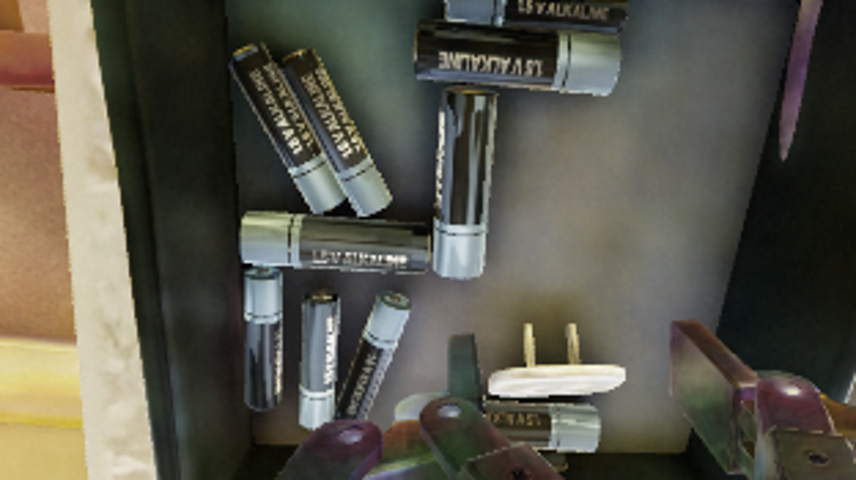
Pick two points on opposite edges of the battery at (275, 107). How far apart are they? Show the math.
Real span ≈ 4.4 cm
Edges: (242, 49), (334, 208)
Span in pixels = sqrt((334 - 242)^2 + (208 - 49)^2) = 184 px
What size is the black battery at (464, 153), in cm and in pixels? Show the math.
Real span ≈ 5.0 cm
Edges: (454, 276), (470, 85)
Span in pixels = sqrt((470 - 454)^2 + (276 - 85)^2) = 192 px
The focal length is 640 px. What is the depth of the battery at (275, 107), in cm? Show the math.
Depth = focal length * real span / span in pixels = 640 * 4.4 / 184 = 15.3 cm
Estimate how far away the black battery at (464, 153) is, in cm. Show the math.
Depth = focal length * real span / span in pixels = 640 * 5.0 / 192 = 16.7 cm
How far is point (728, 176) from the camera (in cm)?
18.3
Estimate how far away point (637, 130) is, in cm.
17.6
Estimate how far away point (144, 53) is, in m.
0.125
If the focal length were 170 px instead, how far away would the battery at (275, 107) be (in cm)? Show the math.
Depth = focal length * real span / span in pixels = 170 * 4.4 / 184 = 4.1 cm
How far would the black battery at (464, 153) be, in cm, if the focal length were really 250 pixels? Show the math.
Depth = focal length * real span / span in pixels = 250 * 5.0 / 192 = 6.5 cm
